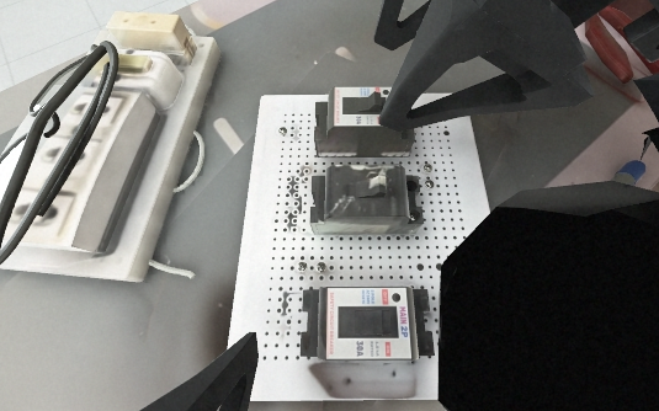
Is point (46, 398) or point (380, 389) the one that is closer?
point (380, 389)

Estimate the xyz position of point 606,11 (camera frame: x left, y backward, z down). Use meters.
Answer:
(-0.261, -0.256, -0.182)

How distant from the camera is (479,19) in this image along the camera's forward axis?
0.071m

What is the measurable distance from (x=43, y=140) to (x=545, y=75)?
0.257 metres

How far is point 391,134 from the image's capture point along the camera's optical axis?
0.180 meters

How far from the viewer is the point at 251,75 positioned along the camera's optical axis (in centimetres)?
25.6

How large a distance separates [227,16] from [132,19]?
3.56 inches

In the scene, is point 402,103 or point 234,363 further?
point 402,103

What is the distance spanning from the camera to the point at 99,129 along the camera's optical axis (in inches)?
7.37

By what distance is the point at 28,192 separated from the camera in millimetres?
175

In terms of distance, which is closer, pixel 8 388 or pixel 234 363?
pixel 234 363

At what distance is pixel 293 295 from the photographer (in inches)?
7.02

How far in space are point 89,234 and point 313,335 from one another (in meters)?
0.138

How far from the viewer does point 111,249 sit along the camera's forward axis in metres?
0.190

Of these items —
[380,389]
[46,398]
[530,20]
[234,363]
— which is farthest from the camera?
[46,398]

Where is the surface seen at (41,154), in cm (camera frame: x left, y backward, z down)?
(16.8, -18.2, -3.0)

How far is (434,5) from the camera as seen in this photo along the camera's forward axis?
85 mm

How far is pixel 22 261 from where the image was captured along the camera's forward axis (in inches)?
7.48

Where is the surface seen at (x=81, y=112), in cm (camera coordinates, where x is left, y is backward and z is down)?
(15.5, -19.3, -5.9)

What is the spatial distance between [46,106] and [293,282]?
0.169 metres

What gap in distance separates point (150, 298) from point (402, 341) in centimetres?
15.7

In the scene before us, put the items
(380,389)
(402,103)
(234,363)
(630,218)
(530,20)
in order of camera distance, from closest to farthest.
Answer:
1. (630,218)
2. (530,20)
3. (234,363)
4. (402,103)
5. (380,389)
